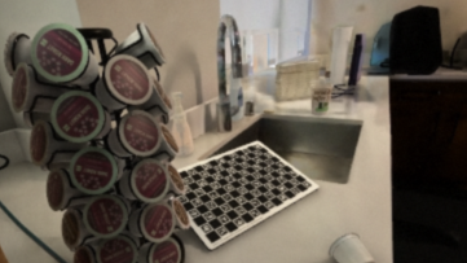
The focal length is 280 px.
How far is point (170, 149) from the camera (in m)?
0.35
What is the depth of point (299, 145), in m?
1.21
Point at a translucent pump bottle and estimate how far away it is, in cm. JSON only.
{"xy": [186, 143], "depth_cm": 82.1}
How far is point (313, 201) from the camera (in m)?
0.57
